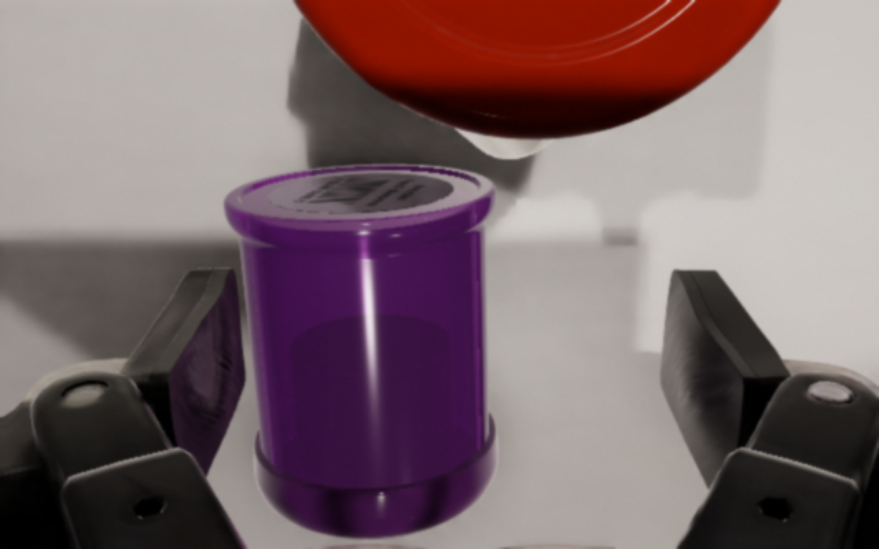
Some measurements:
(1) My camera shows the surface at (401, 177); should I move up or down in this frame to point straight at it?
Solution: Up
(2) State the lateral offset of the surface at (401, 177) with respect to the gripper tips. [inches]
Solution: Left: 0.4 inches
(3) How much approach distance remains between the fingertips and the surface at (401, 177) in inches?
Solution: 0.7 inches
